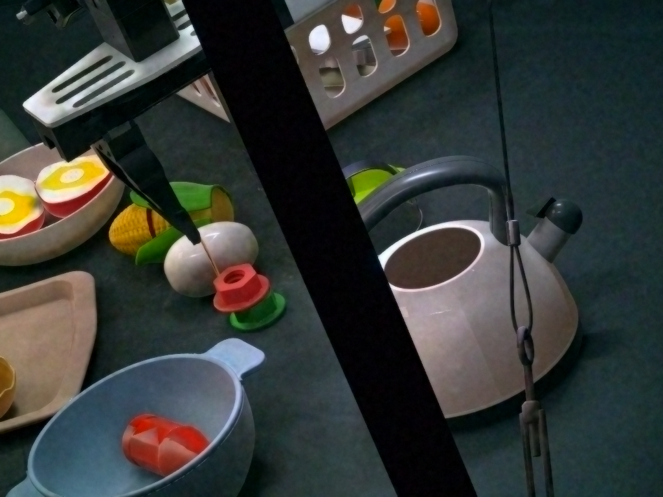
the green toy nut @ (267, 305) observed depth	1.54 metres
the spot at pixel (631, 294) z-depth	1.44 metres
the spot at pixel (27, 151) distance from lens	1.75 metres
